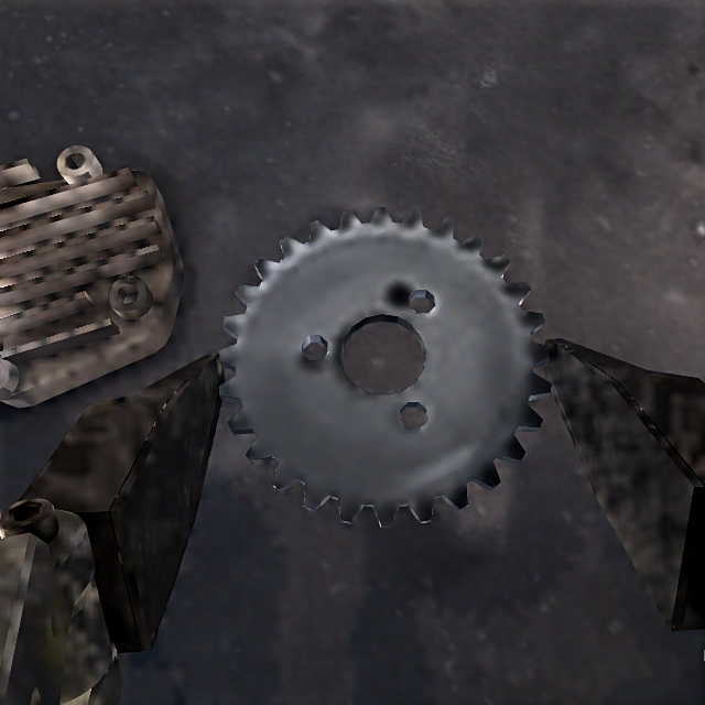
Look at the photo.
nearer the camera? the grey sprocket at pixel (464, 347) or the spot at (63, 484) Should be the spot at (63, 484).
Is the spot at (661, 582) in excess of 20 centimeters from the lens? No
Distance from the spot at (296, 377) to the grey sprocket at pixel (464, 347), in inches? The distance is about 1.3 inches.
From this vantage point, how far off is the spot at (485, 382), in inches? About 5.0 inches from the camera.
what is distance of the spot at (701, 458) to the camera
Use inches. Approximately 3.1 inches.
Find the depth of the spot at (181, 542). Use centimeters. Close to 9.8 centimeters.
